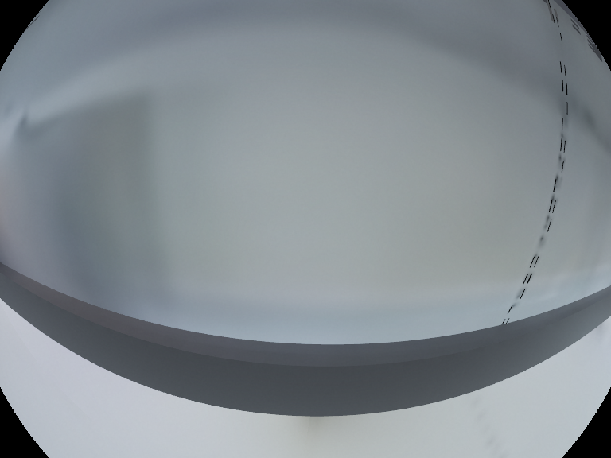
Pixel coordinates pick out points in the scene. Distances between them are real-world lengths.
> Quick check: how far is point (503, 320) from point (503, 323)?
Around 0.2 in
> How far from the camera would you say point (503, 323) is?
Around 9.3 in
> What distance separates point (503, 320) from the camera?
Around 9.2 in
